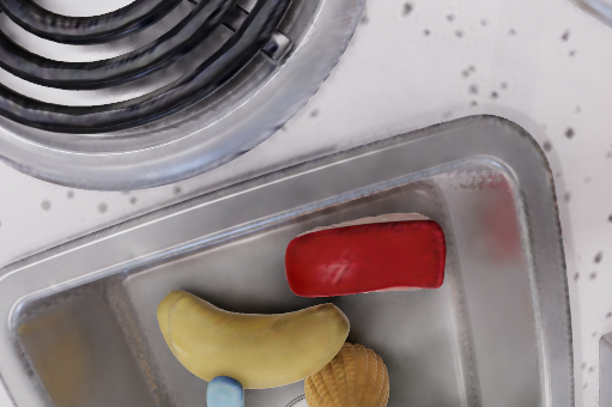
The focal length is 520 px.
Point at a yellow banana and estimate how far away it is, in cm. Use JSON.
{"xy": [248, 350], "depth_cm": 19.2}
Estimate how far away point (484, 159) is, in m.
0.13
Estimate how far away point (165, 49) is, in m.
0.11
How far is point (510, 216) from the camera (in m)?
0.14
